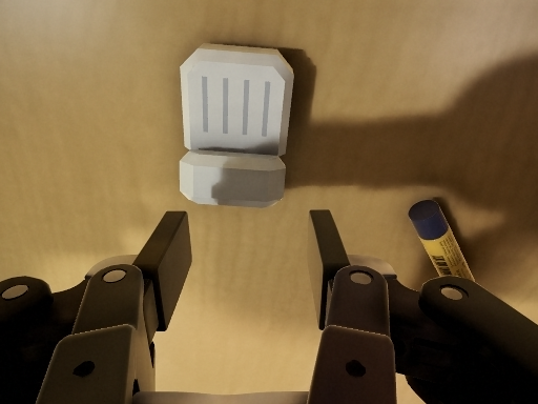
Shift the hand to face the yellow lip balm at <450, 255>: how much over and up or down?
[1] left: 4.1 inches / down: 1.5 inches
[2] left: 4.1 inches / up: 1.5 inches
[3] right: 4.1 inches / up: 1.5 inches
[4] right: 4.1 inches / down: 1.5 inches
[4] right: 4.1 inches / down: 1.5 inches

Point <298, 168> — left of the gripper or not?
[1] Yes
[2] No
[2] No

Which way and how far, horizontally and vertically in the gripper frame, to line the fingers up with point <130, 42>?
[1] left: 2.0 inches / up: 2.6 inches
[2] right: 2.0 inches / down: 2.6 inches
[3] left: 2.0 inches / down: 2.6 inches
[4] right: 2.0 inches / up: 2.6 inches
[1] left: 2.0 inches / up: 2.6 inches

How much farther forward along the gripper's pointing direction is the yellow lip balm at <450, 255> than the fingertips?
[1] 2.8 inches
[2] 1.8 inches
[2] 1.8 inches

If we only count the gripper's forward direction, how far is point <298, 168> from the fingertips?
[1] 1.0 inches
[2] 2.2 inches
[2] 2.2 inches

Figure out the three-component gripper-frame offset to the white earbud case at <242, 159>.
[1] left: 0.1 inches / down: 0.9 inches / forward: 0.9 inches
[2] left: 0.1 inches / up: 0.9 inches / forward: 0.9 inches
[2] left: 0.1 inches / up: 0.9 inches / forward: 0.9 inches

